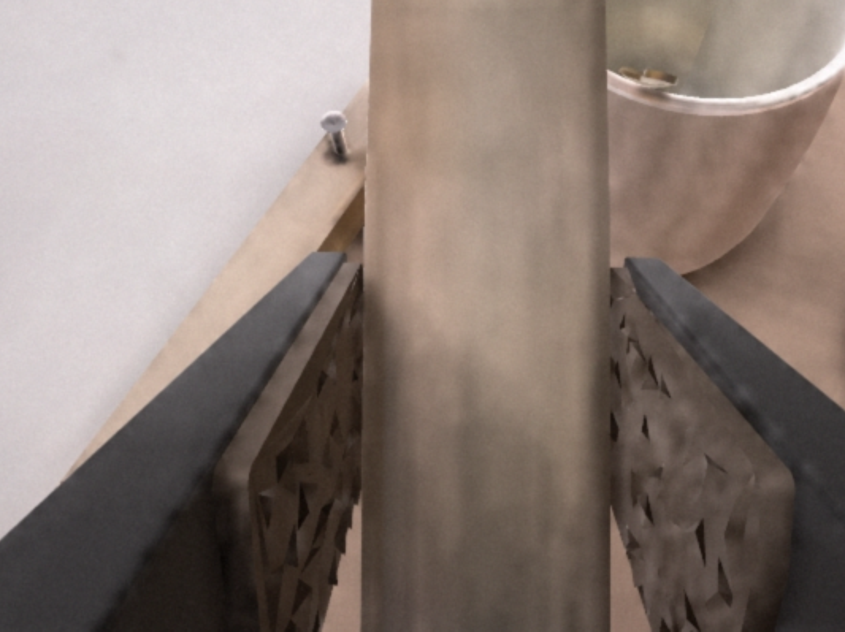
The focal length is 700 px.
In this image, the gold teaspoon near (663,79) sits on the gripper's right.
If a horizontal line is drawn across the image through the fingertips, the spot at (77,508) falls below it.
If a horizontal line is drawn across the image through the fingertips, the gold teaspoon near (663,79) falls above it.
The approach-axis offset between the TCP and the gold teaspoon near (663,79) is 3 in.
